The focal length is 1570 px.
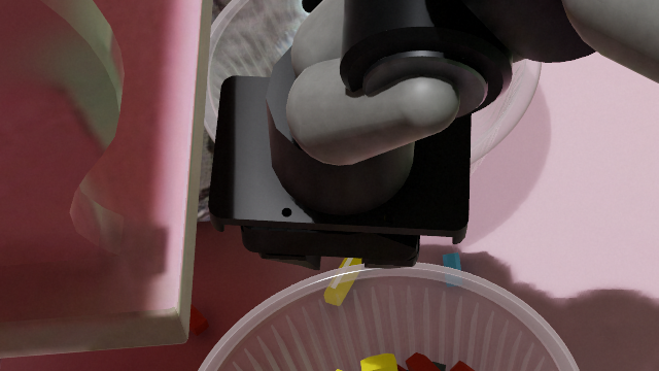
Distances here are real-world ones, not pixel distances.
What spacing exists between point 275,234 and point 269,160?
30 mm

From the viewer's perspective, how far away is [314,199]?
1.980ft

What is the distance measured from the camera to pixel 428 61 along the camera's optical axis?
50.6cm

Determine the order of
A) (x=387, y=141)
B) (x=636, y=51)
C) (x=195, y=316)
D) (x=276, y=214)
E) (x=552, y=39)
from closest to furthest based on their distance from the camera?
(x=636, y=51), (x=552, y=39), (x=387, y=141), (x=276, y=214), (x=195, y=316)

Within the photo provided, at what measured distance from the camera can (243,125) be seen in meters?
0.63

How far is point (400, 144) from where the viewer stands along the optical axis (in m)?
0.54

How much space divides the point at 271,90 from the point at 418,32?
98 mm

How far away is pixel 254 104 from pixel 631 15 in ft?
0.76

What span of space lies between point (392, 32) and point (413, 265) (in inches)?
6.23

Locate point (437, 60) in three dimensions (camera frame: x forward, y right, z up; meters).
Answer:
(0.505, 0.035, 0.040)

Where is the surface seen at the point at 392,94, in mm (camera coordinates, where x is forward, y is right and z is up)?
(516, 21, 30)

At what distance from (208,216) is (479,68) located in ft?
0.93

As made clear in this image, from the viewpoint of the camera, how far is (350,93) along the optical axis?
535 millimetres

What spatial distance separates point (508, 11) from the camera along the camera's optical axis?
474 millimetres

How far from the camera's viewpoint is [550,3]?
46.8 centimetres

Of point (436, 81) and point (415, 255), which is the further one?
point (415, 255)

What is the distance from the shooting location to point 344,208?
0.61 metres

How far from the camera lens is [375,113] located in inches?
20.65

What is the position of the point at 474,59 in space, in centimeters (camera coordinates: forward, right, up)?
(51.0, 4.7, 4.1)

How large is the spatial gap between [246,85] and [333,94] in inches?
4.00

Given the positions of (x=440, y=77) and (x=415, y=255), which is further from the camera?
(x=415, y=255)

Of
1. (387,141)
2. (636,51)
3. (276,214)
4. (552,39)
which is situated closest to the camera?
(636,51)

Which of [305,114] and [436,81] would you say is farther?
[305,114]
